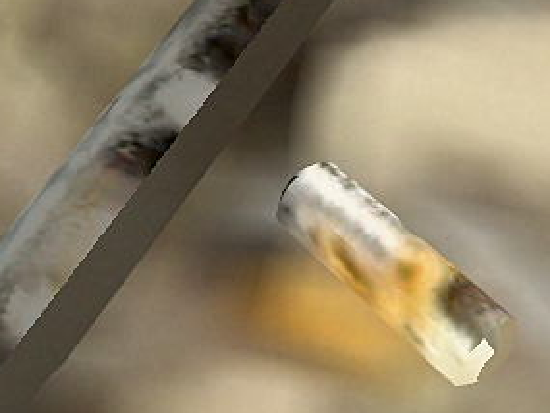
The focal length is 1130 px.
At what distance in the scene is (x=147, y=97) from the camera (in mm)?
161

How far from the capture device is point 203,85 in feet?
0.53

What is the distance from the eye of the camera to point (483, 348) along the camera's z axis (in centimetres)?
14.8

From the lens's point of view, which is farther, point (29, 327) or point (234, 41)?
point (234, 41)

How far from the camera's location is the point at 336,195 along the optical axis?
0.16m

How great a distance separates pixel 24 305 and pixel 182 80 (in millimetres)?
40

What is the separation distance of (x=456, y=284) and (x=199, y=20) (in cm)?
5.4

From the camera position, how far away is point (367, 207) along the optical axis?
0.522 feet

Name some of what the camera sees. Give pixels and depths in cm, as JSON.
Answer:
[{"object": "small silver yellow cylinder", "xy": [410, 286], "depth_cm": 15.2}]

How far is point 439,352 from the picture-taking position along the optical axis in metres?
0.15

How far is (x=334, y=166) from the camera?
16.5 cm

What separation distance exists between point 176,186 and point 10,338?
0.106 feet

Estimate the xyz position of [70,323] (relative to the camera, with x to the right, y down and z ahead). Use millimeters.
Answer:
(-27, 16, 150)

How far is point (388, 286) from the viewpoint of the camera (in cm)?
15.3

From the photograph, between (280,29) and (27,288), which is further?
(280,29)

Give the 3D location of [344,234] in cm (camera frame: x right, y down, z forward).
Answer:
(1.0, 0.4, 15.7)
